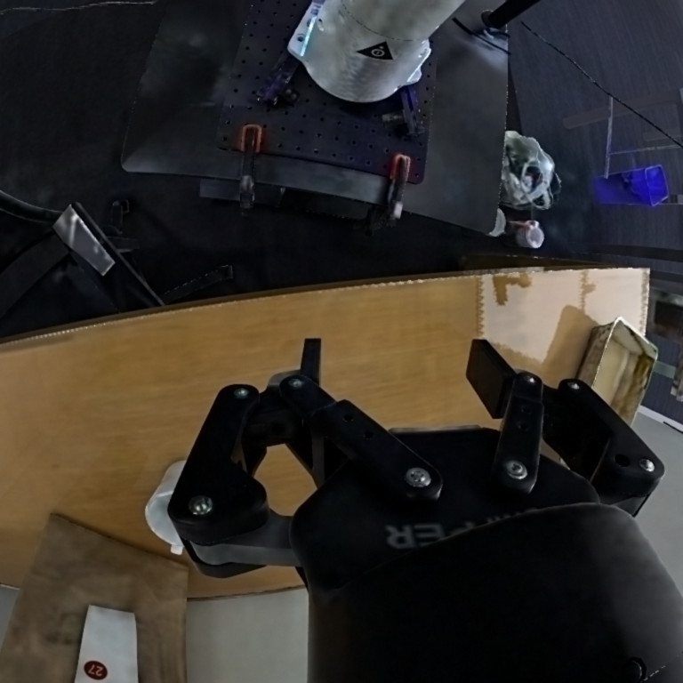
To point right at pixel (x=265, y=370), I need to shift 116 mm left and 140 mm down.
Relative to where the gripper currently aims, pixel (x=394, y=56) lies 37 mm right and 233 mm up.
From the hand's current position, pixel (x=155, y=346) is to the left.
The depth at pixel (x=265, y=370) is 435 mm.
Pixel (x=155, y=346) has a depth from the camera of 394 mm.
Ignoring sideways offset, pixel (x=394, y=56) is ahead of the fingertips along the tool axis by 236 mm.
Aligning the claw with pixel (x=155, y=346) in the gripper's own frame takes 251 mm left and 95 mm down.
